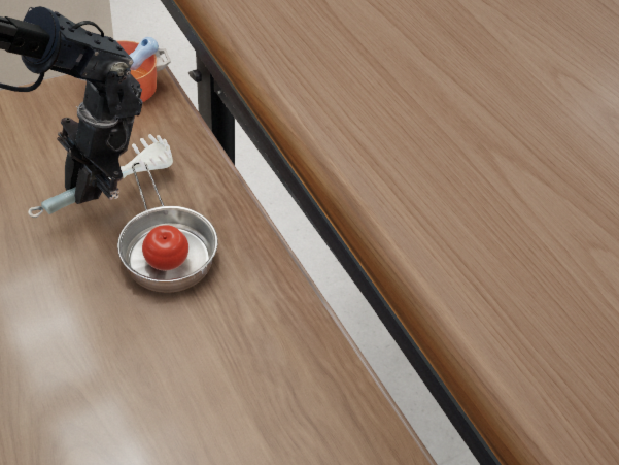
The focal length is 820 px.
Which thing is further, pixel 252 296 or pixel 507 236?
pixel 252 296

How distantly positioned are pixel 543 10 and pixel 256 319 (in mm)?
559

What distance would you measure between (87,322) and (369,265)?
276 millimetres

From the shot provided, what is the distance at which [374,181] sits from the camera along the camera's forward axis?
0.804 meters

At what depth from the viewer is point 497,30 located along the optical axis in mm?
1001

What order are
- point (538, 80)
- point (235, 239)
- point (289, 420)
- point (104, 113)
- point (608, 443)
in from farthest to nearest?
point (538, 80)
point (235, 239)
point (104, 113)
point (289, 420)
point (608, 443)

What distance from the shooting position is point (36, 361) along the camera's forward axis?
754 millimetres

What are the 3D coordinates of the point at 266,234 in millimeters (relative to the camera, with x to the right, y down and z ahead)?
(-46, 2, 877)

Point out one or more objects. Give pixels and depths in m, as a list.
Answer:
- spaghetti server (161,148): 0.915 m

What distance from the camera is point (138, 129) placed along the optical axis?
0.978 metres

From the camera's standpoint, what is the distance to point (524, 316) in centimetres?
70.2

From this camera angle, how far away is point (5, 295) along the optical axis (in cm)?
80.2

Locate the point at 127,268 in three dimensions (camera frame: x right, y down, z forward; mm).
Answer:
(-180, 36, 819)

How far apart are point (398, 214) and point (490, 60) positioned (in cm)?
28.9

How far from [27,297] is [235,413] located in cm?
24.0

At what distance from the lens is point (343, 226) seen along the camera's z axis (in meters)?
0.760

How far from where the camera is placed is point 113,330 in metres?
0.782

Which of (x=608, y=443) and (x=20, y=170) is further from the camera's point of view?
(x=20, y=170)
